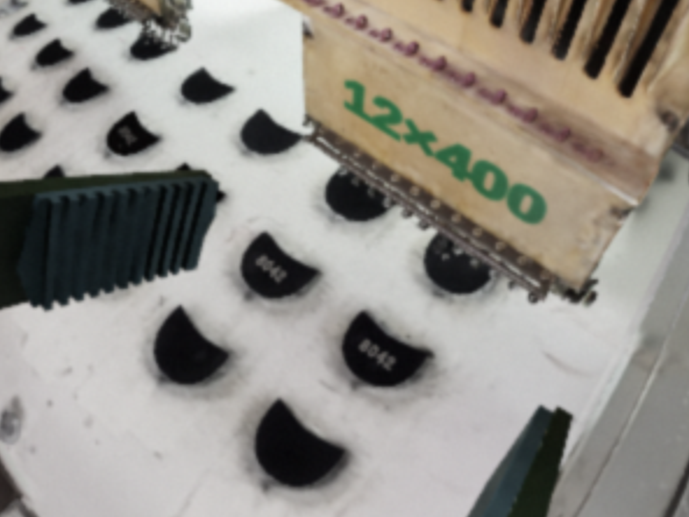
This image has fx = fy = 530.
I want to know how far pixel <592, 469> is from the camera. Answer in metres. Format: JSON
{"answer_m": 0.276}
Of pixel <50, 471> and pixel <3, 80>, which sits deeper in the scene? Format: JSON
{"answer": "pixel <3, 80>"}
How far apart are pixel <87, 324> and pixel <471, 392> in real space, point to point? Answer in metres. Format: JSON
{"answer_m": 0.266}
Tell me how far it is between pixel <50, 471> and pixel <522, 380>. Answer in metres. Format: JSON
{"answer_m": 0.316}
